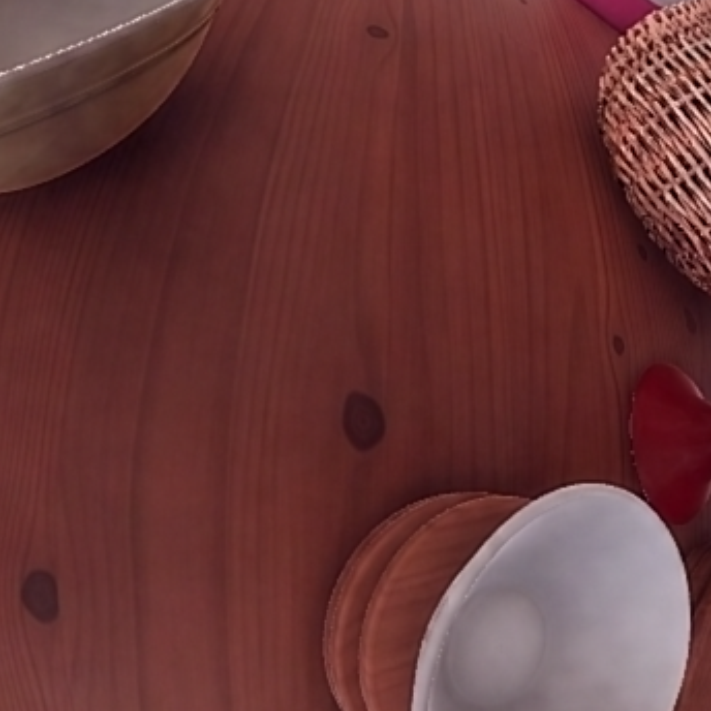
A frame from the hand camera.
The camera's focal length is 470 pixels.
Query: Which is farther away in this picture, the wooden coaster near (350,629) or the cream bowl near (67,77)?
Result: That would be the wooden coaster.
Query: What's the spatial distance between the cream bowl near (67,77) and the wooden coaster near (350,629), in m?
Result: I'd say 0.141 m.
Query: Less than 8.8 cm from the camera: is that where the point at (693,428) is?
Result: no
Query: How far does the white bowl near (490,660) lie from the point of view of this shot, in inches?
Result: The camera is 3.9 in from the white bowl near (490,660).
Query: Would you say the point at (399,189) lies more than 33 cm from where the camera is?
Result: no
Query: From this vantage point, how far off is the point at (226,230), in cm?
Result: Looks like 13.6 cm.
